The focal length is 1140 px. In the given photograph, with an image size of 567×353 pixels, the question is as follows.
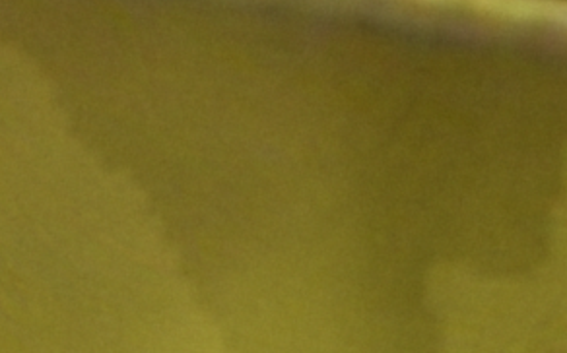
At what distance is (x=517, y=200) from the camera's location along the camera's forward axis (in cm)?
6.5

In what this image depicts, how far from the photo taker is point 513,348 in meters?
0.073

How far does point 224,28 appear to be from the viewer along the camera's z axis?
6.1 centimetres

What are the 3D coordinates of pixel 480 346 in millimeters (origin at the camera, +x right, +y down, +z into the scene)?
(13, 11, 74)

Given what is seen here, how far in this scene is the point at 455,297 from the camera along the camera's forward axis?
7.1 cm

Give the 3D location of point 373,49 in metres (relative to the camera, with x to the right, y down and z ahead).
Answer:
(0.005, -0.007, 0.060)

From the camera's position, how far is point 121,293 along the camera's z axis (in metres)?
0.077

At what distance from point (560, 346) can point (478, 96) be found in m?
0.020

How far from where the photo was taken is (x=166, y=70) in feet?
0.209

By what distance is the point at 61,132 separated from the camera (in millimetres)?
68

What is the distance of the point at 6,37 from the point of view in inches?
2.53

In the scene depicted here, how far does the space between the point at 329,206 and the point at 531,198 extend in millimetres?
12

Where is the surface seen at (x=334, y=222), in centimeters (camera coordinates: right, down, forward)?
(0.3, 0.3, 6.9)

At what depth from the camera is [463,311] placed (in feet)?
0.235
